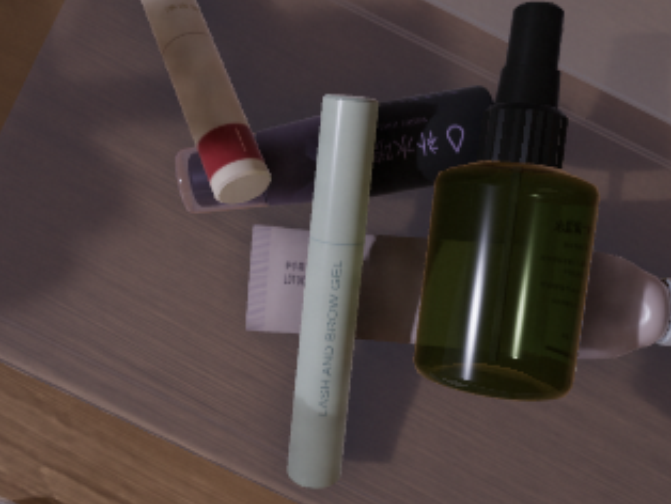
### I'm wondering how far the spot at <535, 37> is from the green spray bottle located at <533, 231>. In centimeters, please.
5.0 cm

### 30 cm — is the pale green tube located at <342, 186> closer than that to the camera?
yes

### How far are the pale green tube located at <342, 186> and the small tube located at <189, 41> from each other (centimeters)?
5.9 cm

### How far is the spot at <340, 255> from where the picture was taken (centimeters)?
18.2 cm

### So how far is the spot at <558, 30> from the spot at <342, 186> (centimeters)?
6.7 cm

### How far from the camera would you say the small tube located at <189, 41> is (centimeters)?
18.9 cm

### Estimate depth: the spot at <535, 37>. In centimeters, please.
17.4 cm

